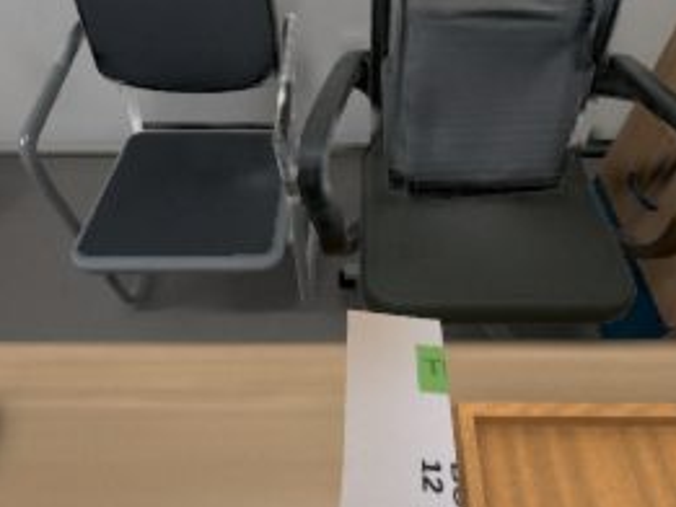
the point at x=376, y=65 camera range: 84.2 centimeters
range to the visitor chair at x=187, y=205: 100.7 centimeters
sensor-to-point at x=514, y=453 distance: 25.0 centimeters
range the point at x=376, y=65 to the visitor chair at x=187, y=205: 48.8 centimeters
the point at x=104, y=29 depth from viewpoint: 99.9 centimeters
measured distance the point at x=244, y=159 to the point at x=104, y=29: 36.6 centimeters
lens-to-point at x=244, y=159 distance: 109.9 centimeters
